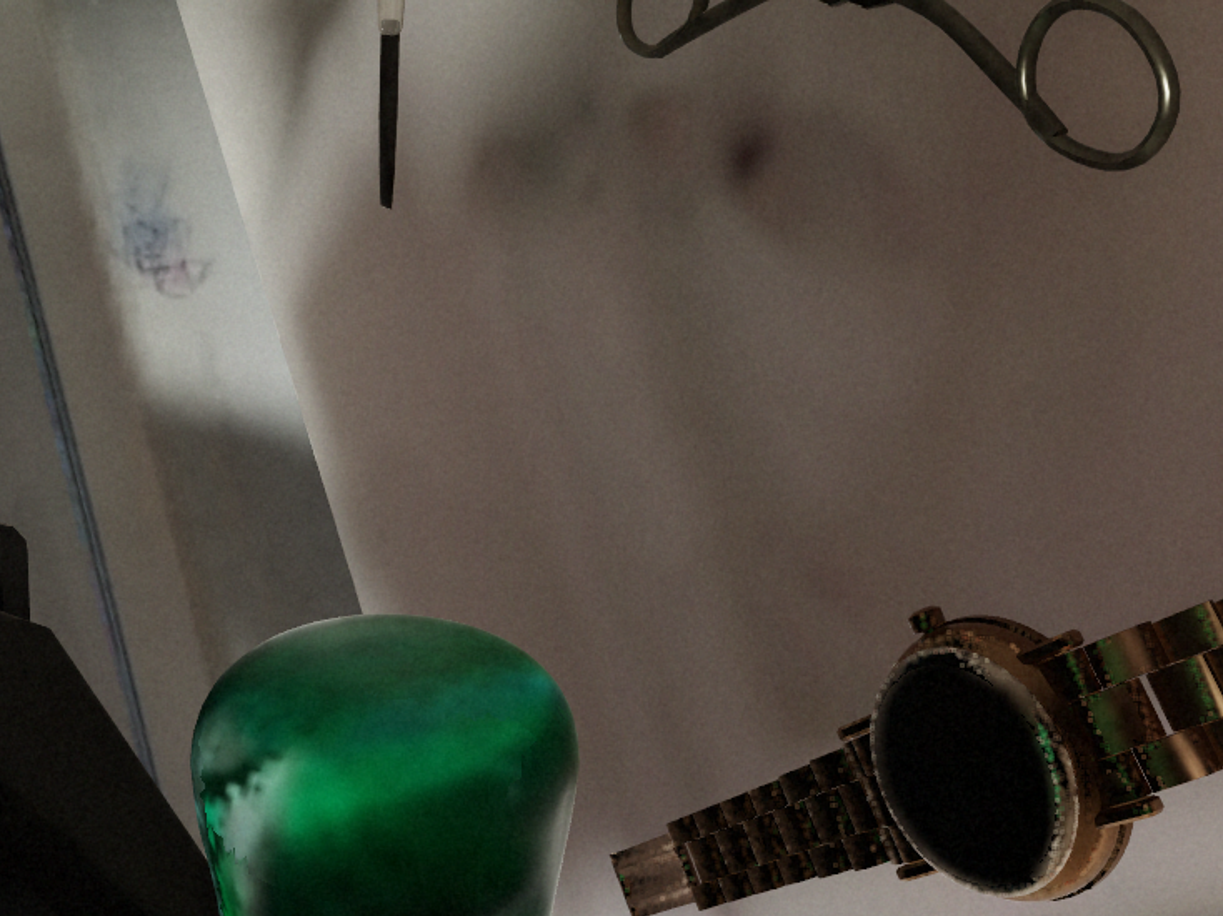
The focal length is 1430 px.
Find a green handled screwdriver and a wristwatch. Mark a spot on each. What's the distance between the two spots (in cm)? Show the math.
Green handled screwdriver: pixel (330, 793), depth: about 8.7 cm
Wristwatch: pixel (980, 776), depth: about 19.3 cm
Offset across the image: about 7.8 cm
Depth offset = 19.3 - 8.7 = 10.6 cm
Straight-line distance = sqrt(offset across the image^2 + depth offset^2) = sqrt(7.8^2 + 10.6^2) = 13.2 cm
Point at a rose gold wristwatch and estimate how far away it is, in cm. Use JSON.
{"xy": [1100, 726], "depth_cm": 18.0}
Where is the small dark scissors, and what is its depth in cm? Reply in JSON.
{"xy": [1045, 127], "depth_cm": 17.9}
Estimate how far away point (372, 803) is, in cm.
8.6
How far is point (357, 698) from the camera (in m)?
0.092
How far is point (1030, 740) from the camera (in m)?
0.185
